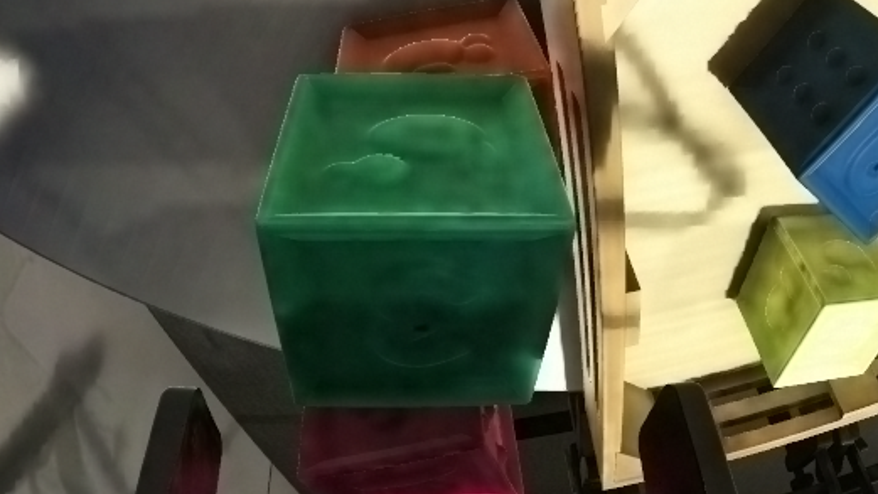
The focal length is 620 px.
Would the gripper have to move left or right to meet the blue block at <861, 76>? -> right
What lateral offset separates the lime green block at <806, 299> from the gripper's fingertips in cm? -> right by 15.5
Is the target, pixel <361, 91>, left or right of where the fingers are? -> left
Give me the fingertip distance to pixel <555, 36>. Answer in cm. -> 10.2
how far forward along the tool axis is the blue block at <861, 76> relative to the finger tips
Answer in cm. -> 6.3
